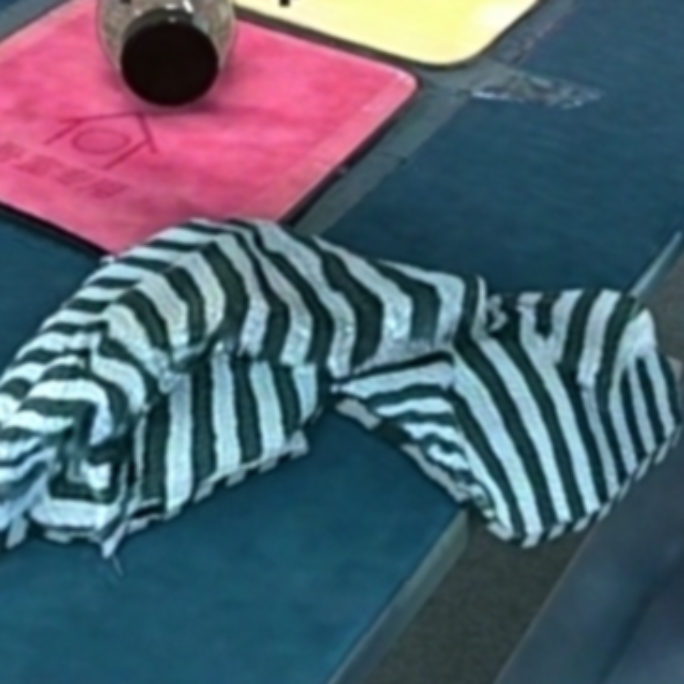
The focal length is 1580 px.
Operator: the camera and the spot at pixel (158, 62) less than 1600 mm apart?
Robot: yes
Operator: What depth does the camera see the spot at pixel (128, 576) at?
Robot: approximately 735 mm
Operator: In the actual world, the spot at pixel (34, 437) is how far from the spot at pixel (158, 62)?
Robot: approximately 351 mm
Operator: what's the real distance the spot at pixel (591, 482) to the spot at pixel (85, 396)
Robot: approximately 259 mm
